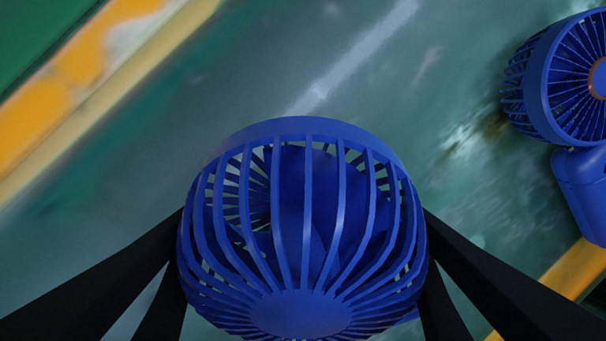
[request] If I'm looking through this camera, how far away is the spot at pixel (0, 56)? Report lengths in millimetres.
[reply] 138 mm
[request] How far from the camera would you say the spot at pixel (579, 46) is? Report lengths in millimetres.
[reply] 169 mm
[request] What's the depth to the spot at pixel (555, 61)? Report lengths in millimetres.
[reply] 178 mm
